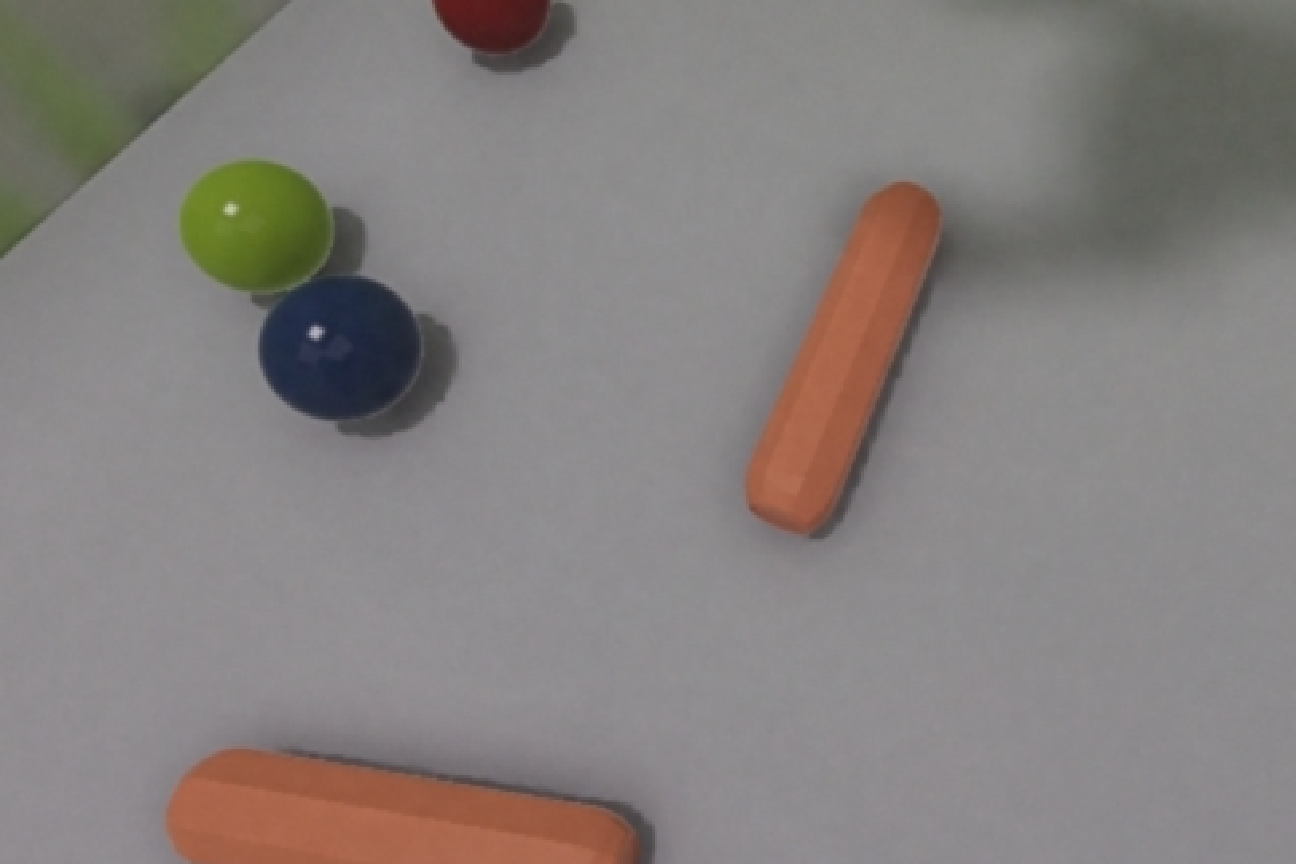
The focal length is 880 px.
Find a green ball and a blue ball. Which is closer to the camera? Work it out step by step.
Green ball: at (280, 248), depth ~ 21.3 cm
Blue ball: at (317, 334), depth ~ 18.5 cm
Compare the depths: 18.5 < 21.3
Answer: blue ball
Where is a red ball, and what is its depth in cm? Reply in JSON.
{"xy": [503, 9], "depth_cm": 24.5}
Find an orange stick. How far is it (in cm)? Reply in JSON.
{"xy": [444, 835], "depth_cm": 14.7}
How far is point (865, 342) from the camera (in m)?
0.184
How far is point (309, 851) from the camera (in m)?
0.148
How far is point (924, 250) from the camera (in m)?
0.198
